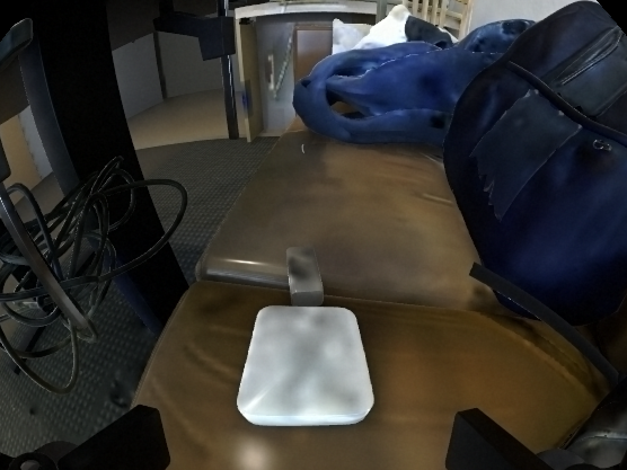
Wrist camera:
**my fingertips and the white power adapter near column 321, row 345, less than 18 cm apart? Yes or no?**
yes

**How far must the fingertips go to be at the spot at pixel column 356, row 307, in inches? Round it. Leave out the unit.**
6

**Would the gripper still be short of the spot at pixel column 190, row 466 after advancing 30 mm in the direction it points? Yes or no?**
yes

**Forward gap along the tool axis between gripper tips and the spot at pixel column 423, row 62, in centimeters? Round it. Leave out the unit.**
18

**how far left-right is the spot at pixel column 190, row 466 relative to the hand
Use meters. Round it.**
left 0.07

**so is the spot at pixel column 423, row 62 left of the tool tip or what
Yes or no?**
no

